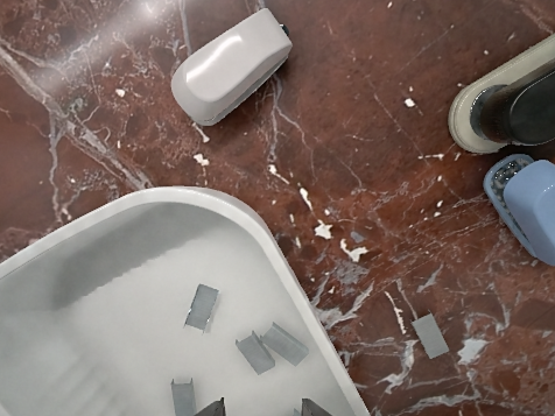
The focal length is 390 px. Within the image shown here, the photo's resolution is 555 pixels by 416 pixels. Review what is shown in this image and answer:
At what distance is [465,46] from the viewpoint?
0.210m

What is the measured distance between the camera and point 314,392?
0.247 metres

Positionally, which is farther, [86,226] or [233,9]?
[233,9]

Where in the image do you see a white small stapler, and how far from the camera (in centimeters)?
[202,86], 17.5 centimeters

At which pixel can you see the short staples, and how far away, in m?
[427, 332], 0.234 m

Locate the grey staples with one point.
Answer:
(203, 308)

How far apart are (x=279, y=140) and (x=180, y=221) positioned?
0.074 meters

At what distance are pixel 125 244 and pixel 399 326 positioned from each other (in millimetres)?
176

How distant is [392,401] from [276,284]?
0.377 feet

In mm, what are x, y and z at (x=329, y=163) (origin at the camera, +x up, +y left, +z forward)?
(24, -29, 222)

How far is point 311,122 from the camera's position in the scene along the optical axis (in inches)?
8.59

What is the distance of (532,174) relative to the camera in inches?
7.59

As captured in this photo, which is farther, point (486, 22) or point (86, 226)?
point (486, 22)

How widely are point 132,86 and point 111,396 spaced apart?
19.2cm

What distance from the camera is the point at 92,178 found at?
0.739ft

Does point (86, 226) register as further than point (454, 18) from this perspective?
No

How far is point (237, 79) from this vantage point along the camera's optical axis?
179 mm

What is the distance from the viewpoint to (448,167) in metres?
0.222

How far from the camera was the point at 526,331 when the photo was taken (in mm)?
240

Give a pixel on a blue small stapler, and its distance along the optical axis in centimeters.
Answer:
(549, 226), 19.3 centimeters

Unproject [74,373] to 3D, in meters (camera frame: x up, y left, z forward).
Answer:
(-0.102, 0.125, 0.227)
